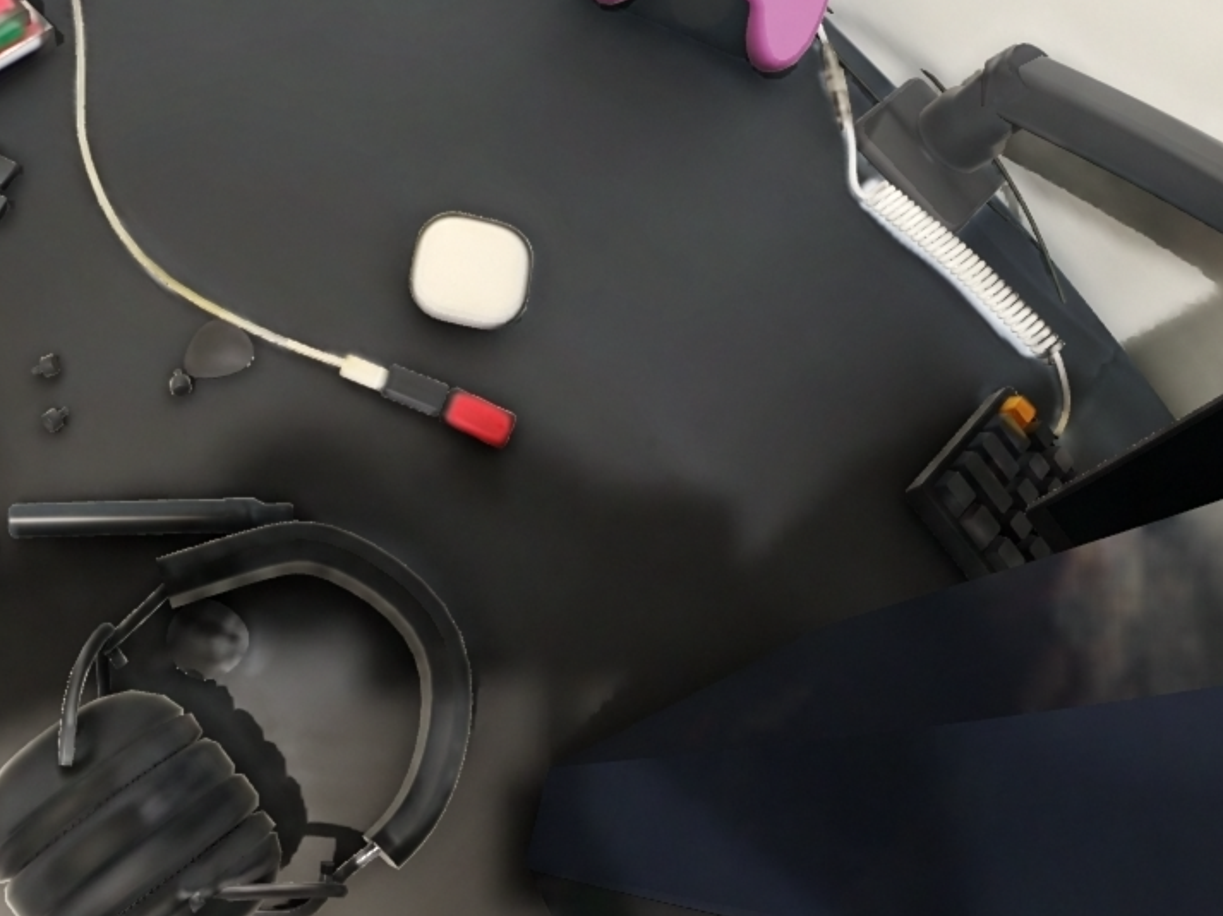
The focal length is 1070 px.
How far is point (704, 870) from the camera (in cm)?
29.2
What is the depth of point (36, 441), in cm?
44.8
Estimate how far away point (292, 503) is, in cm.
47.7
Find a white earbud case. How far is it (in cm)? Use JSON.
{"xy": [465, 289], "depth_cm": 49.7}
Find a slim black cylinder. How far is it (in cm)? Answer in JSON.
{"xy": [139, 522], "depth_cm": 44.2}
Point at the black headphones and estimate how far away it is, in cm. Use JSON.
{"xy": [95, 865], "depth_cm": 34.3}
